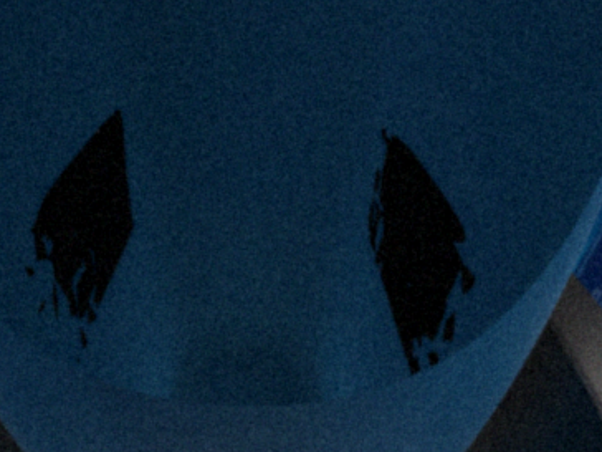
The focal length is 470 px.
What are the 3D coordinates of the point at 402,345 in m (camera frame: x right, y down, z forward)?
(0.014, 0.016, 0.063)

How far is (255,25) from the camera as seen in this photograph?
3.20 inches

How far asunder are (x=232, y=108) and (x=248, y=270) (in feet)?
0.174

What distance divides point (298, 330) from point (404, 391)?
5.07 inches

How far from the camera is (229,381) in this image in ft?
0.453

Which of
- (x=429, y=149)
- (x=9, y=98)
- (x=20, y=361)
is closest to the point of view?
(x=20, y=361)

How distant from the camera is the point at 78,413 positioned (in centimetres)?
1.7

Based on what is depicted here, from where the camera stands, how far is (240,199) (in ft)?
0.375

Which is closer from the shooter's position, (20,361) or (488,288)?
(20,361)

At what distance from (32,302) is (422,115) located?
5.1 cm

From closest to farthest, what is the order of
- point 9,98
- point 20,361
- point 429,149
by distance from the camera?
point 20,361 → point 9,98 → point 429,149

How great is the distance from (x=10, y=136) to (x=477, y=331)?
0.046m

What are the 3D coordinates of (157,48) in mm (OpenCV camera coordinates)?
(-26, -32, 79)

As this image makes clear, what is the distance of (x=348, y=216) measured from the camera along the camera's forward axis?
99 mm

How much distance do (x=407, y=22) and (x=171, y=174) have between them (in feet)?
0.199

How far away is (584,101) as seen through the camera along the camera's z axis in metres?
0.024

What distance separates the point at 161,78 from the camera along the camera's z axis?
0.083 meters

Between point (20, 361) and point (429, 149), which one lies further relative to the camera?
point (429, 149)

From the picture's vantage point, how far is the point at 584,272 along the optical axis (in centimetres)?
15.0

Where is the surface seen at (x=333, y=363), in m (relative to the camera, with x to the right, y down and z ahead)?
(0.009, 0.036, 0.118)

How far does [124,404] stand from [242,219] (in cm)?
10.4

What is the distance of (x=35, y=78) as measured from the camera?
42 millimetres
